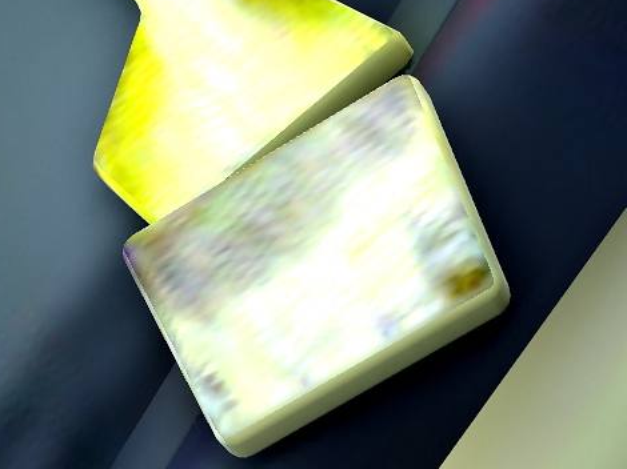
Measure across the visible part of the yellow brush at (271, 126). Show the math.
Physical size ~ 5.9 cm
Endpoints: (113, 190), (390, 78)
Size in the image = sqrt((390 - 113)**2 + (190 - 78)**2) = 299 px
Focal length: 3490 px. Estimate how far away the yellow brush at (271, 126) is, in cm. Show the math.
Depth = focal length * physical size / size in the image = 3490 * 5.9 / 299 = 68.9 cm
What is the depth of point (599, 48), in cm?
68.2
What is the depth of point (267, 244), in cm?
67.1
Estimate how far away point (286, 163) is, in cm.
67.8
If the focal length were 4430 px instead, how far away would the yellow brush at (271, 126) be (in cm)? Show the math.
Depth = focal length * physical size / size in the image = 4430 * 5.9 / 299 = 87.4 cm
